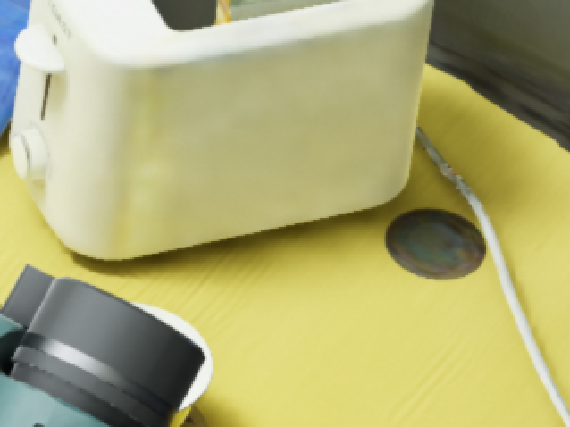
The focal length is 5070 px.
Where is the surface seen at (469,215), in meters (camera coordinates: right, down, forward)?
(0.108, 0.001, 2.991)

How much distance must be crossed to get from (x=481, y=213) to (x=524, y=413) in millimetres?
144

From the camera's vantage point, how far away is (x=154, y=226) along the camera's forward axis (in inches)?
114.15

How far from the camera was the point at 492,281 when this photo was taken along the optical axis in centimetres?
295.2

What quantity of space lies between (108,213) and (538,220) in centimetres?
27.4

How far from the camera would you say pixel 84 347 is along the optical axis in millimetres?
2153

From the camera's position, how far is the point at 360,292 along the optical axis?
2.932 meters

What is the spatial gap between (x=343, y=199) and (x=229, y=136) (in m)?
0.107

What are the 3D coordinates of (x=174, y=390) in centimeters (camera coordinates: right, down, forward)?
(-4.7, 7.6, 216.9)

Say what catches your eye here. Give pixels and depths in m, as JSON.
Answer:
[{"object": "cream toaster", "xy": [133, 147], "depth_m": 2.850}]

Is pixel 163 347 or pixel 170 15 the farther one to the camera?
pixel 170 15

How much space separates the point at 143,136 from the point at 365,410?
199 mm

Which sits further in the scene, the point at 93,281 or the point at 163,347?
the point at 93,281

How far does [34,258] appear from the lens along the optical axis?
9.576 feet

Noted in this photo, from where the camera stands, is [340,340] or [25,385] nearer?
[25,385]

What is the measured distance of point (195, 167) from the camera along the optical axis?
288.0cm

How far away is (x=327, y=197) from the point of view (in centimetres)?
294.4

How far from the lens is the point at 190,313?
290.1cm
